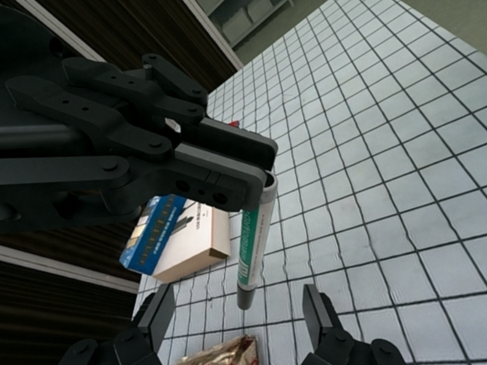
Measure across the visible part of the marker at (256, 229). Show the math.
Physical size ≈ 1.5 cm
Edges: (241, 227), (268, 232)
Size in pixels = sqrt((268 - 241)^2 + (232 - 227)^2) = 27 px
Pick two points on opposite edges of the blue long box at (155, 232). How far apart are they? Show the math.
Physical size ≈ 7.1 cm
Edges: (136, 224), (168, 239)
Size in pixels = sqrt((168 - 136)^2 + (239 - 224)^2) = 35 px
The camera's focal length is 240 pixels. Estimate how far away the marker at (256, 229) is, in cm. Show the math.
Distance from the camera = focal length * physical size / size in pixels = 240 * 1.5 / 27 = 13.3 cm
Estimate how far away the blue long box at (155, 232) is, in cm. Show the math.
Distance from the camera = focal length * physical size / size in pixels = 240 * 7.1 / 35 = 48.7 cm
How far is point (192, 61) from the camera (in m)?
1.241
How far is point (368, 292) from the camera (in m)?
0.267
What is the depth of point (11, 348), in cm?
47.8
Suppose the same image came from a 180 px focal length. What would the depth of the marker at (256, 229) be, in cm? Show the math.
Distance from the camera = focal length * physical size / size in pixels = 180 * 1.5 / 27 = 10.0 cm
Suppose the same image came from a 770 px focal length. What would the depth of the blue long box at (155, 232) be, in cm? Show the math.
Distance from the camera = focal length * physical size / size in pixels = 770 * 7.1 / 35 = 156.2 cm
